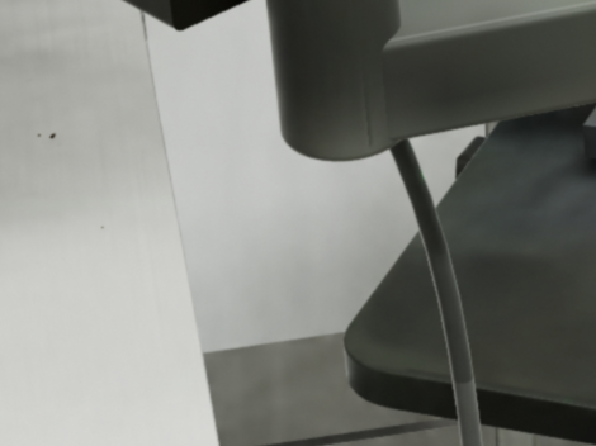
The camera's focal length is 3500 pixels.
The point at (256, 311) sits 5 ft from the camera.
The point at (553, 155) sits 4 ft from the camera.
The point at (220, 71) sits 5 ft from the camera.
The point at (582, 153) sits 4 ft from the camera.
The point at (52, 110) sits 4 ft from the camera.
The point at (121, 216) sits 4 ft from the camera.
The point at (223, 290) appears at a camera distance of 5 ft.
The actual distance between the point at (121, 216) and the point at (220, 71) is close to 1 ft.
